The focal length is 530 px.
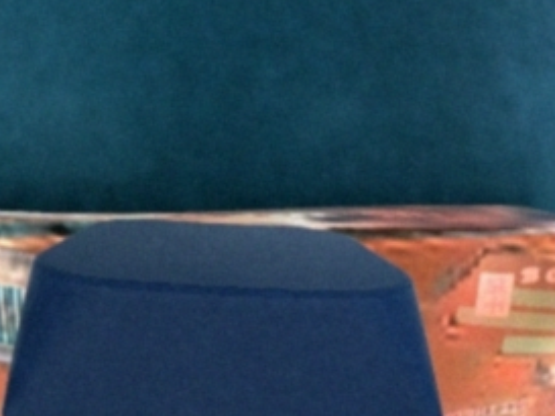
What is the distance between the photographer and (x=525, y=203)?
0.636 ft

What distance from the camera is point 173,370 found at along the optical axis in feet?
0.21

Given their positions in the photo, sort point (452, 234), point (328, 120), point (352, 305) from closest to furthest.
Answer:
point (352, 305), point (452, 234), point (328, 120)

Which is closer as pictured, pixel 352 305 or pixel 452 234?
pixel 352 305

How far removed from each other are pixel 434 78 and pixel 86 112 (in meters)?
0.12

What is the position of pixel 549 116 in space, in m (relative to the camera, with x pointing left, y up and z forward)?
(-0.109, 0.033, 0.192)

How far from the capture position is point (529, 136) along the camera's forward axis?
7.54 inches

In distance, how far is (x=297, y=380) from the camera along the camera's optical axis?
0.216 feet

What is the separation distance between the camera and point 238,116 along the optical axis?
17.9 centimetres

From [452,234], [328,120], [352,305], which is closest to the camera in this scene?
[352,305]

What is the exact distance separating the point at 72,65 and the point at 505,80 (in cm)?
16.0

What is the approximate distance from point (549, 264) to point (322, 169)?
0.08 meters

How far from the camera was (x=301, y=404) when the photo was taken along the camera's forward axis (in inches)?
2.60

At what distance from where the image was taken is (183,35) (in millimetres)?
175

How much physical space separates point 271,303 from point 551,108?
17.5 centimetres

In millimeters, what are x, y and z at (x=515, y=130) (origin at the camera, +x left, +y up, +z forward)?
(-92, 27, 191)

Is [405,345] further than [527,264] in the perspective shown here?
No

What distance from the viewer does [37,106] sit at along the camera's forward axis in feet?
0.56

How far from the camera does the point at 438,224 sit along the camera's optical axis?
0.15 m

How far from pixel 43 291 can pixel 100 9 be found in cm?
13.7

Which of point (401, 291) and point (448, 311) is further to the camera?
point (448, 311)

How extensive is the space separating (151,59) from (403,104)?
0.296 feet

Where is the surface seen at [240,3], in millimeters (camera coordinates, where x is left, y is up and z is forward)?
(12, 71, 175)
